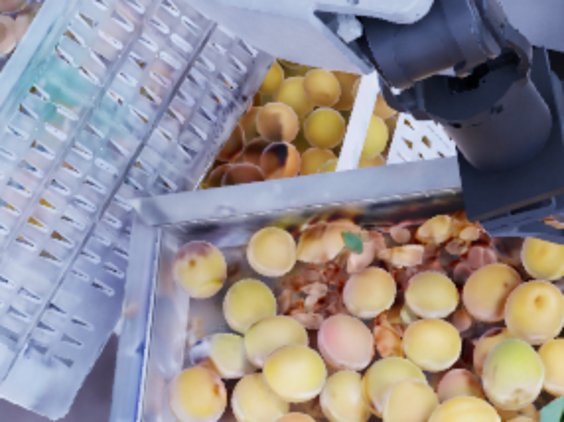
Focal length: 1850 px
The actual distance between the spot at 417,316 and the white crate seen at 162,111 is close to thirty-four centimetres.
The actual distance between the spot at 322,363 and the spot at 484,121 is close to thirty-four centimetres.
The actual distance between the spot at 434,52 and the spot at 432,409 is close to thirty-four centimetres.
The actual distance between the spot at 409,89 and the spot at 403,273 is close to thirty-one centimetres.
Comparing how far the spot at 322,363 and the white crate seen at 162,111 are from the camera, the farther is the white crate seen at 162,111.
Seen from the camera, the spot at 484,121 lies at a depth of one hundred three centimetres.
In camera coordinates, the spot at 417,316 has a depth of one hundred thirty-two centimetres.
